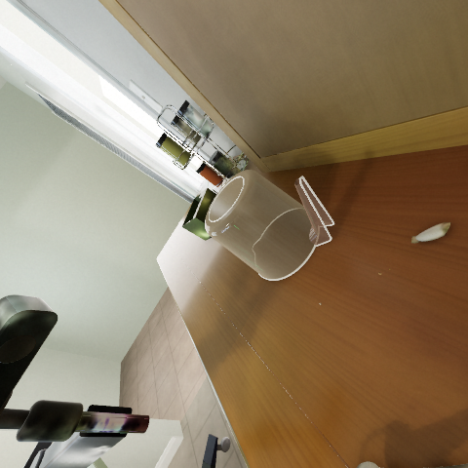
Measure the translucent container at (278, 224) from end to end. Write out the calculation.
Actual size ≈ 15.3 cm
Opposite edges: (231, 178), (306, 261)
Size in the image = √((306 - 231)² + (261 - 178)²) = 112 px
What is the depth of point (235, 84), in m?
0.34
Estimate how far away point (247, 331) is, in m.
0.31
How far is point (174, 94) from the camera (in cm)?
67.3
